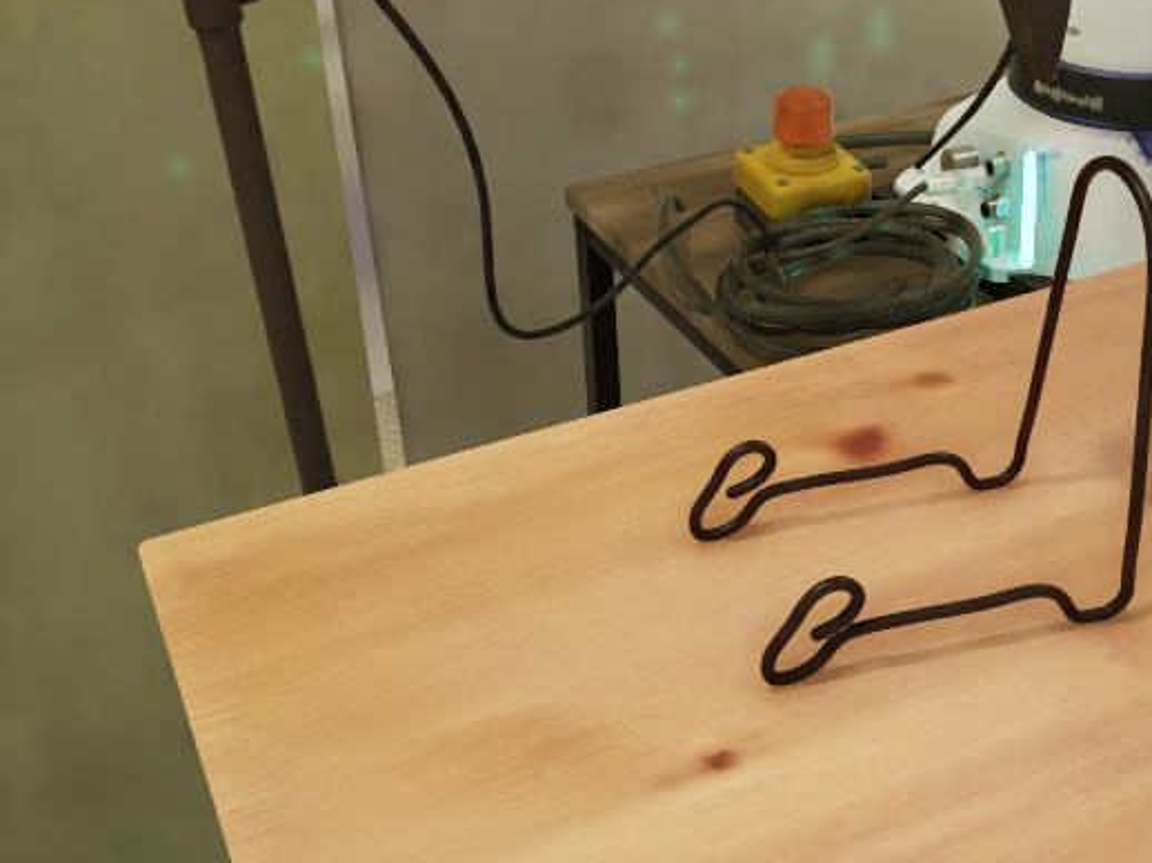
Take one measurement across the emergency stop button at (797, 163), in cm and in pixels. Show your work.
Physical size ≈ 8.2 cm
Edge pixels: (780, 91), (808, 210)
Apparent size = √((808 − 780)² + (210 − 91)²) = 122 px
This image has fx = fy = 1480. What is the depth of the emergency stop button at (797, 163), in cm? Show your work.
Depth = focal length × physical size / apparent size = 1480 × 8.2 / 122 = 99.5 cm
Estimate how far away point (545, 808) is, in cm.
39.3
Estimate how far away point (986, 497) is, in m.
0.508
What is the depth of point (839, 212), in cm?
99.0
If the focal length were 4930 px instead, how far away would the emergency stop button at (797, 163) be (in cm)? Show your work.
Depth = focal length × physical size / apparent size = 4930 × 8.2 / 122 = 331.4 cm
